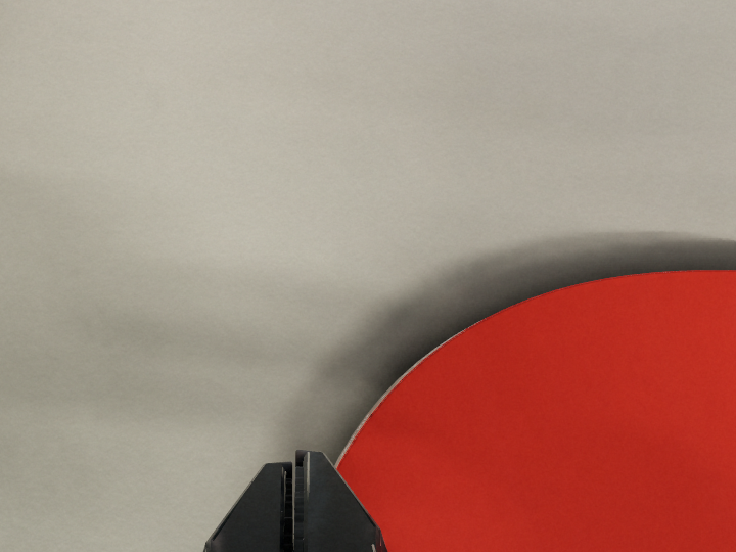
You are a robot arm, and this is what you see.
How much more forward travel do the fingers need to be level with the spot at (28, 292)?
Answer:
67 millimeters
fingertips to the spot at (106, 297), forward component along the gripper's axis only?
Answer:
66 millimeters
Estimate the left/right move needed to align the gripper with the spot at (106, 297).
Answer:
left 40 millimeters
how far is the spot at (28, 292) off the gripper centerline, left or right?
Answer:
left 58 millimeters
